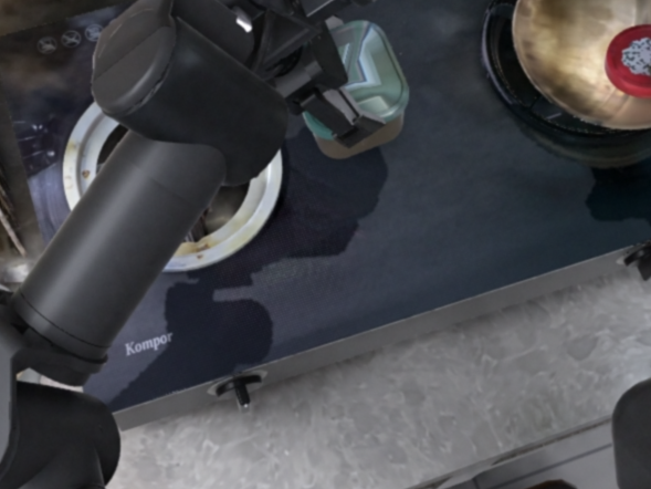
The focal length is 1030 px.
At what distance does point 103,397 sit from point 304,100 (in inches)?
12.82

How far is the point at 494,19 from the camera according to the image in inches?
42.29

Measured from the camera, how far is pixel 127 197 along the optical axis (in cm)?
67.2

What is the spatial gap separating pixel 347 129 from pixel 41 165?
1.073 ft

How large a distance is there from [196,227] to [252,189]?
6.6 centimetres

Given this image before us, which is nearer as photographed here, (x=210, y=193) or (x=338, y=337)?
(x=210, y=193)

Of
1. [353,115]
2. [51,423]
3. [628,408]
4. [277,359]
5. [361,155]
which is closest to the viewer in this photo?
[628,408]

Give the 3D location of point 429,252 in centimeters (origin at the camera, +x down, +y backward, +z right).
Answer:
(0.8, -98.6, 9.9)

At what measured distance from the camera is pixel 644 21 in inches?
42.04

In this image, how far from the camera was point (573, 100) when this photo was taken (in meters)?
1.020

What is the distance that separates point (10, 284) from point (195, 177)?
0.520 m

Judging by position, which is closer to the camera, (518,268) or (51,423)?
(51,423)

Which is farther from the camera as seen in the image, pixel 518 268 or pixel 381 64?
pixel 518 268

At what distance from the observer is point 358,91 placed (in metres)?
0.905

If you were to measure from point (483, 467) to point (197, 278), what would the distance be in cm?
87.0

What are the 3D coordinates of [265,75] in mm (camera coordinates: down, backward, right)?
(-133, -809, -47)

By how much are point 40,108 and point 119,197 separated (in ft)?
1.261

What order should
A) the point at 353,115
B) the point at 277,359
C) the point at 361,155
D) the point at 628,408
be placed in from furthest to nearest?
1. the point at 361,155
2. the point at 277,359
3. the point at 353,115
4. the point at 628,408

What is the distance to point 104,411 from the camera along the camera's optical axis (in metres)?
0.724

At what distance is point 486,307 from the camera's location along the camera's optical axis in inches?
42.44

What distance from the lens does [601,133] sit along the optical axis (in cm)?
103.0

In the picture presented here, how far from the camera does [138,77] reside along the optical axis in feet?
2.063

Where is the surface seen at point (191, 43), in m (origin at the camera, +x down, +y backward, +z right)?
(-0.127, -0.645, -0.085)
